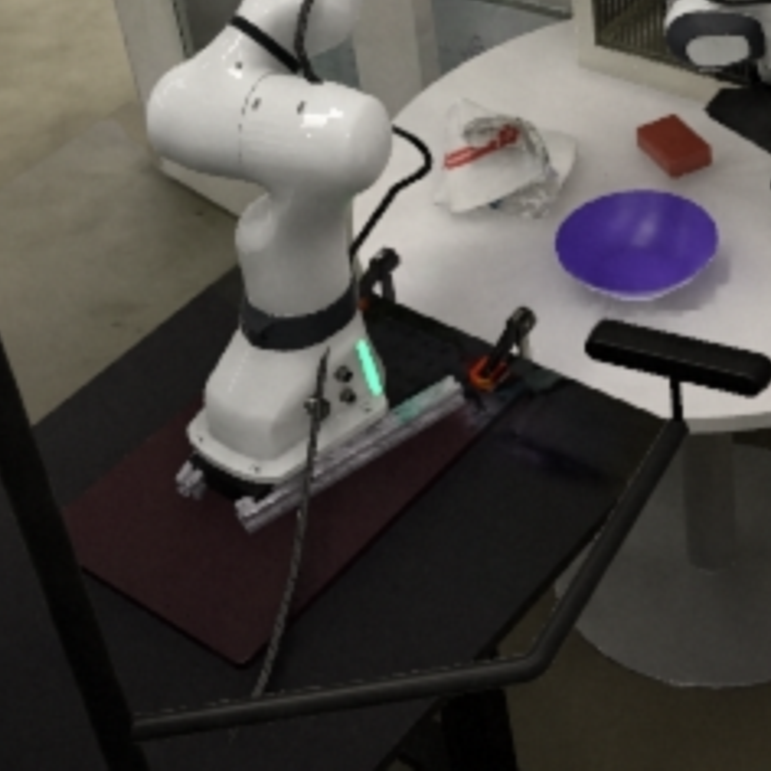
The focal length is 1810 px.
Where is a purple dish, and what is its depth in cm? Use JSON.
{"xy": [658, 259], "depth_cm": 227.1}
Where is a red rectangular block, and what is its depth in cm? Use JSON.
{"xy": [671, 132], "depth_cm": 243.8}
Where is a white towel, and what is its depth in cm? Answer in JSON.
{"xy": [521, 151], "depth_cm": 235.8}
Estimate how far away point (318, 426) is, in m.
1.827
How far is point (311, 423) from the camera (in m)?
1.828
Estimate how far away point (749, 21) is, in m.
1.988
